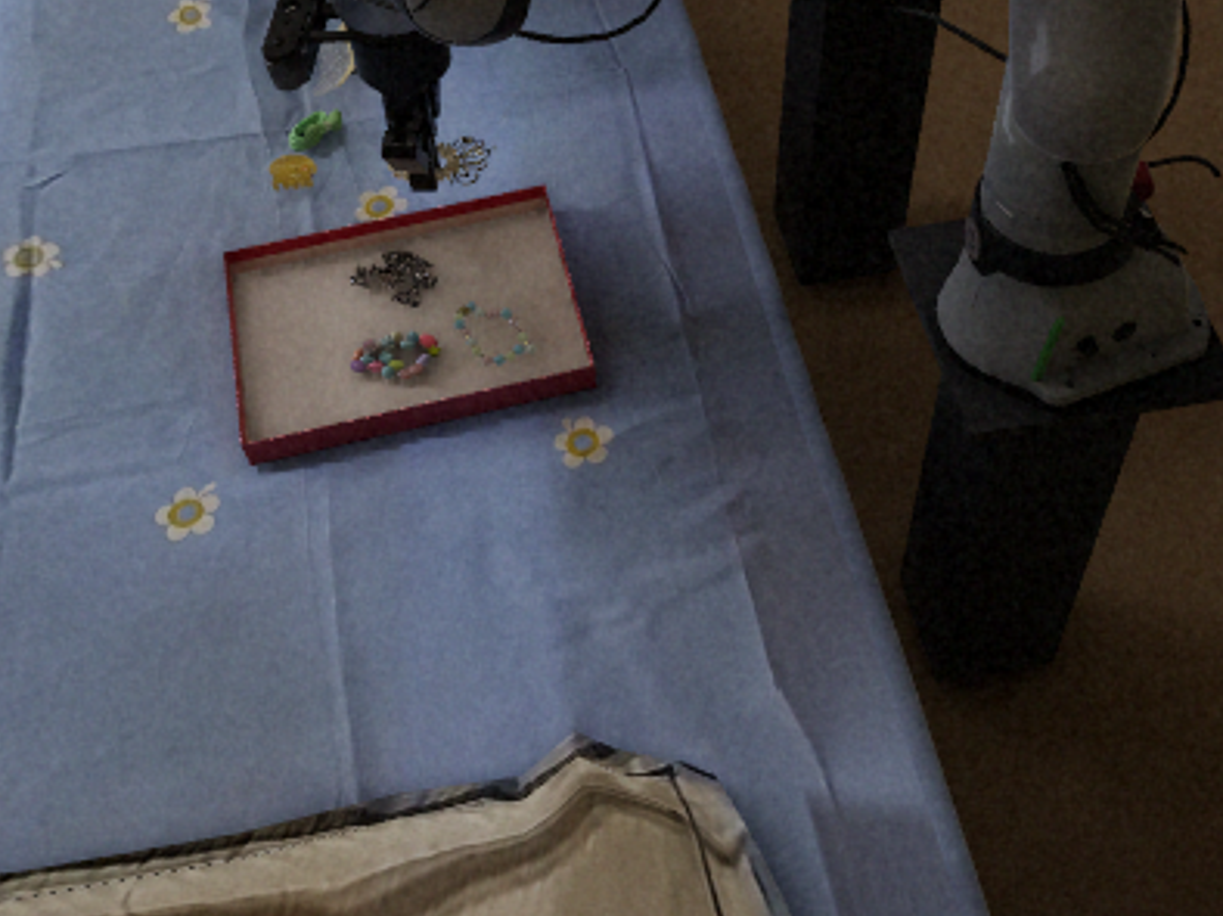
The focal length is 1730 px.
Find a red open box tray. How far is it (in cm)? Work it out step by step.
Pixel: (299, 395)
Endpoints: (233, 360), (570, 283)
Size in the image = √((570 − 233)² + (360 − 283)²) = 346 px
Actual size ≈ 28.7 cm
Distance from the camera = focal length × actual size / size in the image = 1730 × 28.7 / 346 = 143.5 cm
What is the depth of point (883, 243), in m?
2.148
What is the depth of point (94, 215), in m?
1.538
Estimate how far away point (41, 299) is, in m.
1.473
